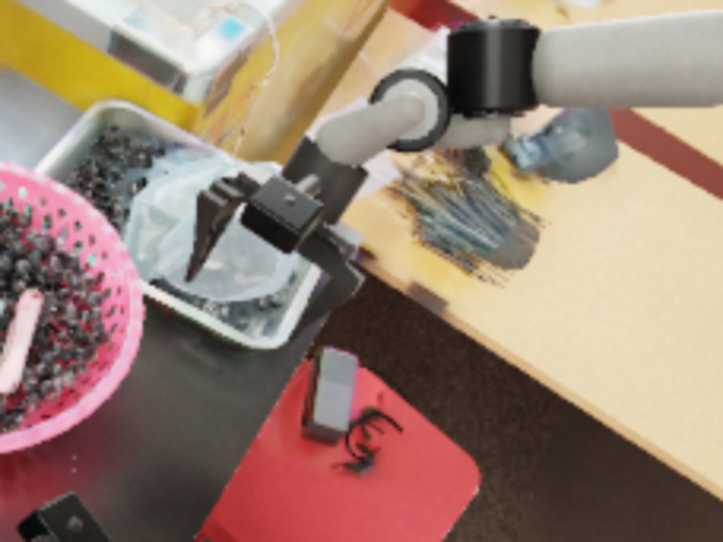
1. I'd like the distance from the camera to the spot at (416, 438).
Roughly 127.6 centimeters
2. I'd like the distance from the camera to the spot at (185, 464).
Roughly 82.0 centimeters
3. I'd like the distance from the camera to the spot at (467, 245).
Roughly 147.8 centimeters
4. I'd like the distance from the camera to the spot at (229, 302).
Roughly 95.3 centimeters
